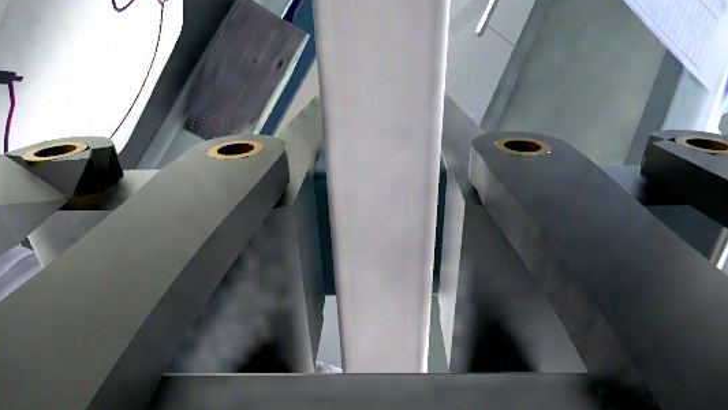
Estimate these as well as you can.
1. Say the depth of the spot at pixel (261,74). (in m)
The depth is 0.635 m.
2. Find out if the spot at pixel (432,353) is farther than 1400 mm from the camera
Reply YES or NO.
NO
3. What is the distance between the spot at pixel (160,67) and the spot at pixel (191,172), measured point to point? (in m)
They're about 0.440 m apart.
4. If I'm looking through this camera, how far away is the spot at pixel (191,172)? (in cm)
4.0 cm, roughly.
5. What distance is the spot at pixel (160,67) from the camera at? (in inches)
It's roughly 16.4 in from the lens.
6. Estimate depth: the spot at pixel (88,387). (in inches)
The depth is 0.7 in.
